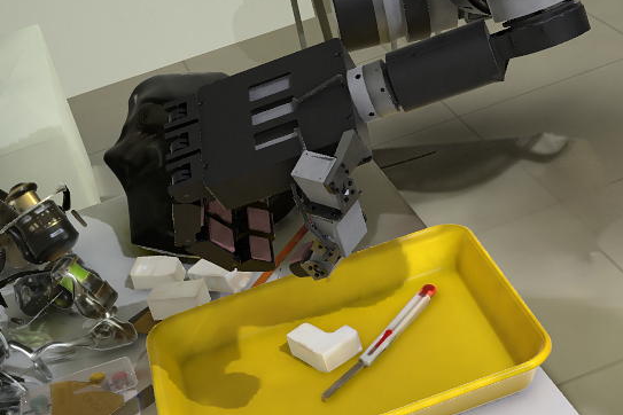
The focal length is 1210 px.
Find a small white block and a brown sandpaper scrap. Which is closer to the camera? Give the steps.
Small white block: pixel (171, 271), depth ~ 144.2 cm
Brown sandpaper scrap: pixel (72, 413), depth ~ 125.3 cm
Compare the depths: 125.3 < 144.2
Closer: brown sandpaper scrap
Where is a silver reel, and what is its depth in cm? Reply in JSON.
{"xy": [75, 288], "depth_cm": 131.0}
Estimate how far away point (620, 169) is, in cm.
292.4
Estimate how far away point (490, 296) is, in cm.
124.9
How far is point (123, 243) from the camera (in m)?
1.580
